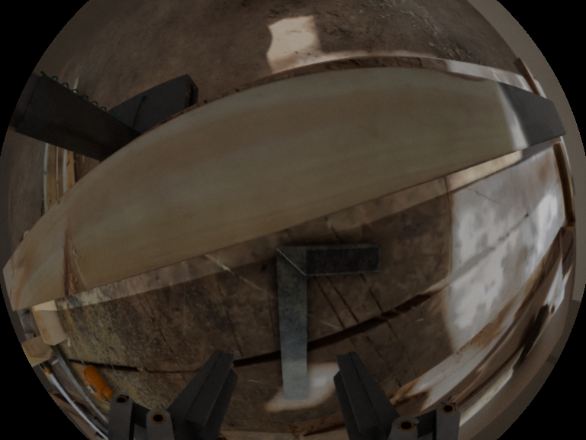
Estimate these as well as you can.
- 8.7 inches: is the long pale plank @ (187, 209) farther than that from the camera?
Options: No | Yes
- No
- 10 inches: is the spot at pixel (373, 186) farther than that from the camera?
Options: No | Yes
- No
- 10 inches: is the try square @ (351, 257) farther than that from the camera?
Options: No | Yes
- No
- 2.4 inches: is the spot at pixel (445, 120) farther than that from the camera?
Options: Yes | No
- Yes
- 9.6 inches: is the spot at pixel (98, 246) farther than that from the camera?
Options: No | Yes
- No
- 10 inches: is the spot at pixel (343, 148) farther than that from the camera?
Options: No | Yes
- No
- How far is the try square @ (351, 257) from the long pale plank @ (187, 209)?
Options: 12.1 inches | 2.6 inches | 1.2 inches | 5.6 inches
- 5.6 inches
